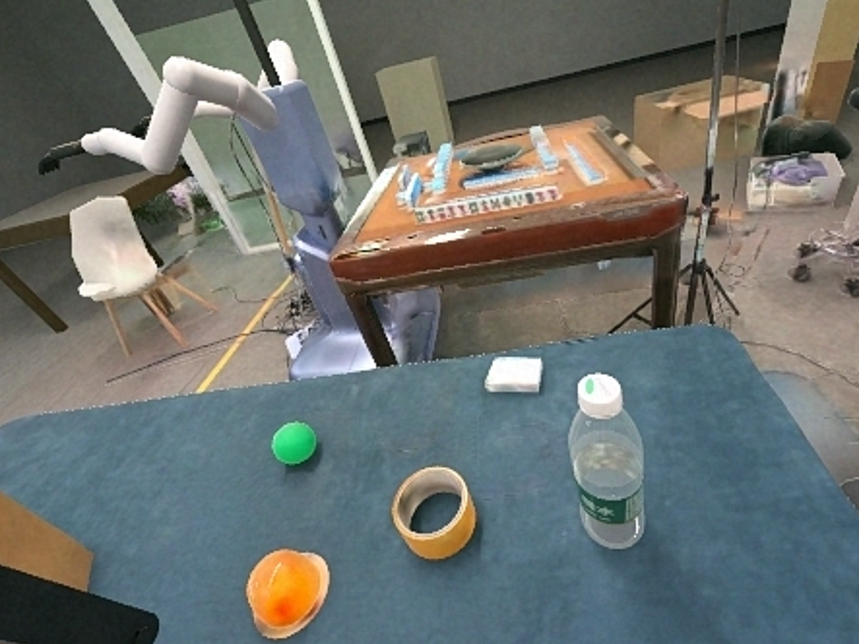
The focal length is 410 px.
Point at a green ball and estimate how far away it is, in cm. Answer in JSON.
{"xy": [286, 443], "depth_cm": 58.2}
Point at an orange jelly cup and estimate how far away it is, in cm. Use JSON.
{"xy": [295, 588], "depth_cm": 43.4}
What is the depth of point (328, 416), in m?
0.682
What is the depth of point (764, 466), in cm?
47.2
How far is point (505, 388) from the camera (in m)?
0.638
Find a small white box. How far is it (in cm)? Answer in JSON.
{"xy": [524, 379], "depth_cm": 62.9}
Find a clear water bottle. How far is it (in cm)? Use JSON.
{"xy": [615, 466], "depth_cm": 34.0}
